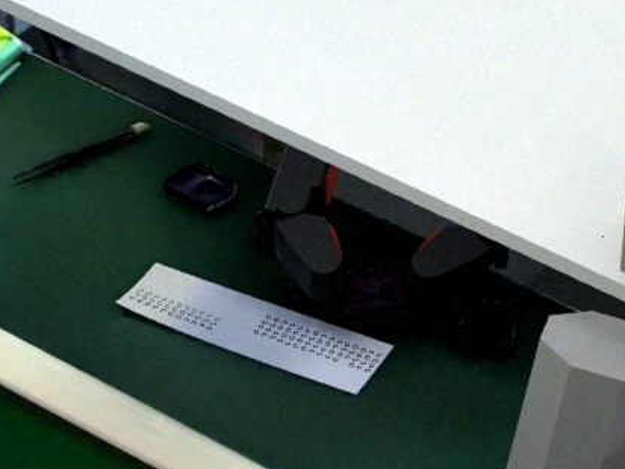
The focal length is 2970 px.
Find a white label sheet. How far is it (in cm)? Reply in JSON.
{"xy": [232, 330], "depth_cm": 213.4}
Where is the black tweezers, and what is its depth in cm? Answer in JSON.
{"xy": [82, 150], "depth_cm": 228.2}
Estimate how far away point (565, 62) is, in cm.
129.9
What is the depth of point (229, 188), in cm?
225.8
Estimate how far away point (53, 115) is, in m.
2.332
